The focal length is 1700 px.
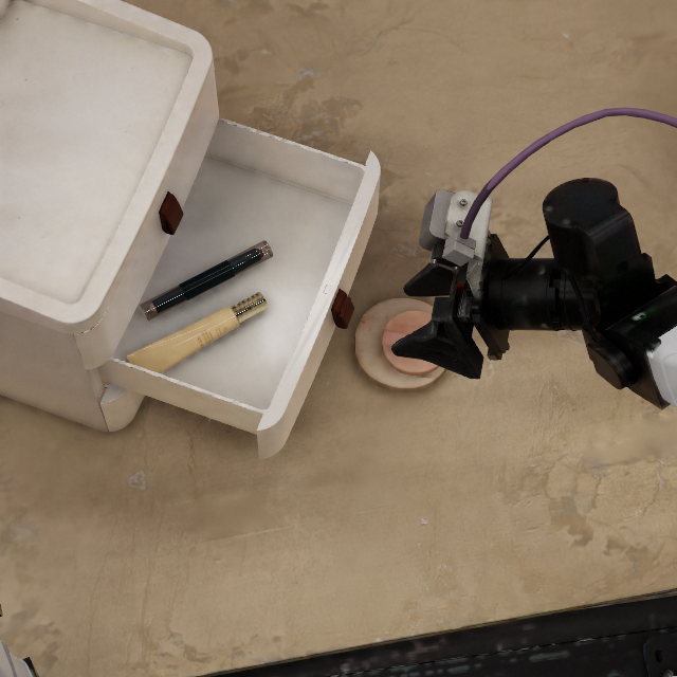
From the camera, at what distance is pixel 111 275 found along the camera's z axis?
129.7cm

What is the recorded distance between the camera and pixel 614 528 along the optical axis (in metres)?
1.484

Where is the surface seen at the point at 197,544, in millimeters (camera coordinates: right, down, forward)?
(-122, 178, 1475)

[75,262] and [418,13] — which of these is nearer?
[75,262]

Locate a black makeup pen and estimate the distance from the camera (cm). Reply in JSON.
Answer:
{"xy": [194, 282], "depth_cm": 145.8}

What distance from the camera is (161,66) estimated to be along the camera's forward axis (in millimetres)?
1378

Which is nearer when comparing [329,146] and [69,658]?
[69,658]

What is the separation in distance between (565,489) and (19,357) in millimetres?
486

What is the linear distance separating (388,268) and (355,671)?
1.221ft

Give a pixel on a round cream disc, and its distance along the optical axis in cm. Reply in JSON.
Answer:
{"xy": [369, 358], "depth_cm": 152.7}

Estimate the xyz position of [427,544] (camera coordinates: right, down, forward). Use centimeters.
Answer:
(7.8, 17.9, 147.7)

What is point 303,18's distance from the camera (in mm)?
1675

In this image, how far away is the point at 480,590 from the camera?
1462mm

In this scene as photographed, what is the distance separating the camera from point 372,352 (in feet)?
5.015

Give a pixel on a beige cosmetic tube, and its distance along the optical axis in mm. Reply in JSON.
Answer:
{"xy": [202, 332], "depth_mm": 1440}

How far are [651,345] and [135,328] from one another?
18.47 inches

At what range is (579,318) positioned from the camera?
1.301 m

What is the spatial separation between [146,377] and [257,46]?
0.430 metres

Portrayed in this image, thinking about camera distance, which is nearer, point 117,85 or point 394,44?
point 117,85

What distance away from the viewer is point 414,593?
4.792 feet
